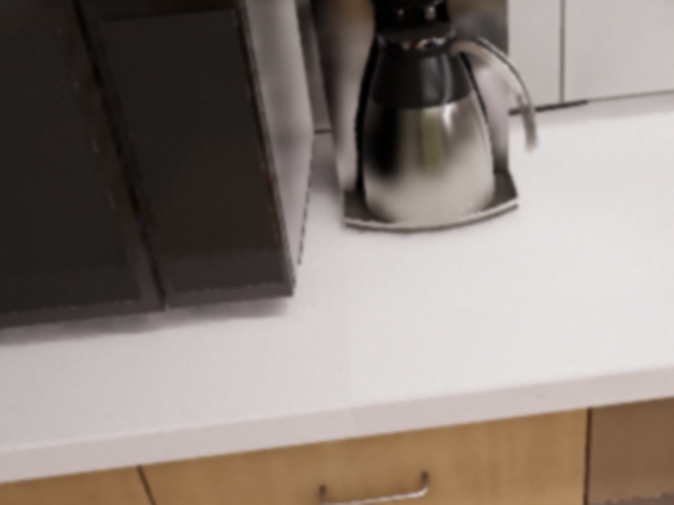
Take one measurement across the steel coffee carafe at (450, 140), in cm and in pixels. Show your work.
Physical size: about 21.0 cm
Edge pixels: (450, 25), (450, 223)
Size in the image = 223 - 25 = 198 px
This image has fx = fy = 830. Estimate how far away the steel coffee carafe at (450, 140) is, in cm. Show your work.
Depth = focal length * physical size / size in the image = 830 * 21.0 / 198 = 88.0 cm
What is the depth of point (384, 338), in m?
0.791
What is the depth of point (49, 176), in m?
0.720
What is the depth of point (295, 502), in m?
0.810
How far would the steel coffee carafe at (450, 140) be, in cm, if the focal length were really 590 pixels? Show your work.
Depth = focal length * physical size / size in the image = 590 * 21.0 / 198 = 62.6 cm
